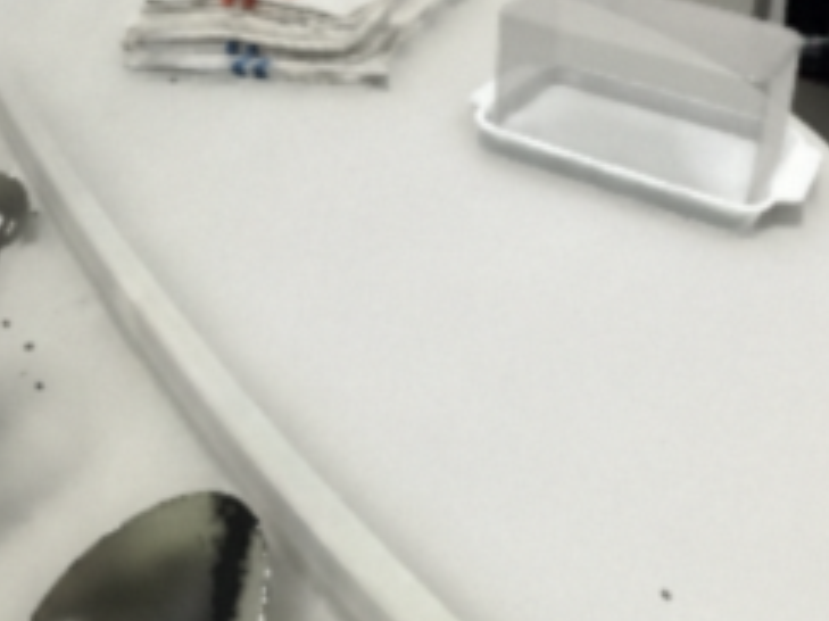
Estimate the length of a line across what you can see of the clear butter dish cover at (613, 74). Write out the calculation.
True size ≈ 14.4 cm
Endpoints: (498, 43), (787, 122)
Apparent size = √((787 - 498)² + (122 - 43)²) = 300 px
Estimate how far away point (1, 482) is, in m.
0.23
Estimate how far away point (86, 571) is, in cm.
19.3
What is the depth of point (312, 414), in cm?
28.1
